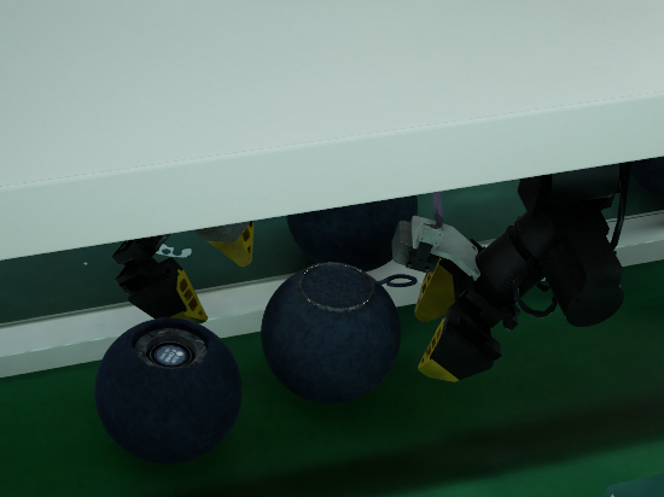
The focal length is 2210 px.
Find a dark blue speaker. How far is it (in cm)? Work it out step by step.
Position in the image: (157, 410)
Edge pixels: (115, 443), (220, 339)
Size in the image = sqrt((220 - 115)**2 + (443 - 339)**2) = 148 px
Real size ~ 12.9 cm
Distance = focal length * real size / size in the image = 2210 * 12.9 / 148 = 192.6 cm
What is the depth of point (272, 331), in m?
2.024
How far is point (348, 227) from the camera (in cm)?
212.2
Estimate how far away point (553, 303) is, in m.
2.009
